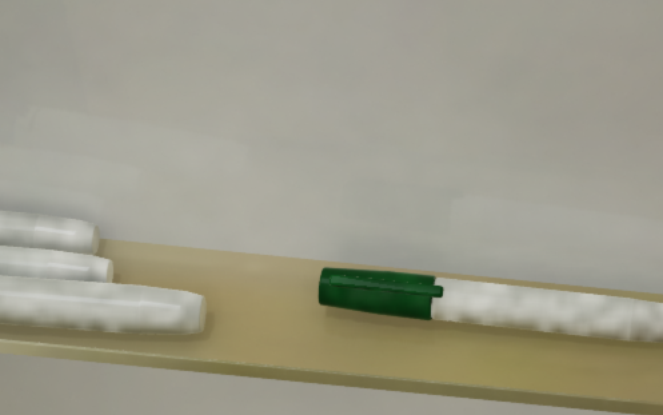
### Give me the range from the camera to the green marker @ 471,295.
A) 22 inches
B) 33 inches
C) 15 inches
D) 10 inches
B)

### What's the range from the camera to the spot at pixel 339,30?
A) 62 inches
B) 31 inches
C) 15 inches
B)

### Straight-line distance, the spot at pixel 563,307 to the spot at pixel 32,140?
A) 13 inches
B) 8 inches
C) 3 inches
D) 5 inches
B)

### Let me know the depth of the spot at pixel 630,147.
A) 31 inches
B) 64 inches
A)

